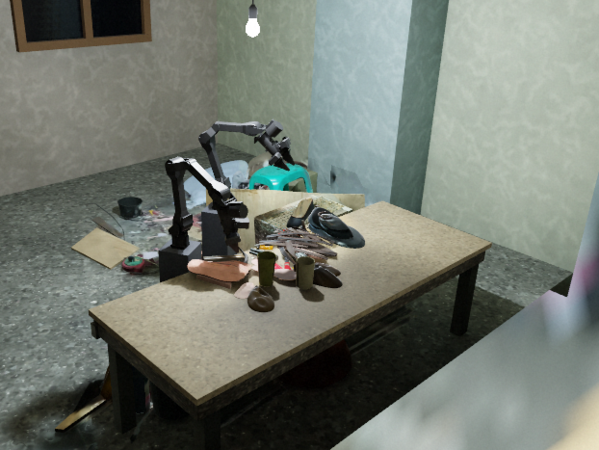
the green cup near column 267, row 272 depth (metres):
2.50
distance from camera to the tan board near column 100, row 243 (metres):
4.03
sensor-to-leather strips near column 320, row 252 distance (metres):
2.79
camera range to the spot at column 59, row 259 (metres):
3.85
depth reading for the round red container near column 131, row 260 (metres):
3.73
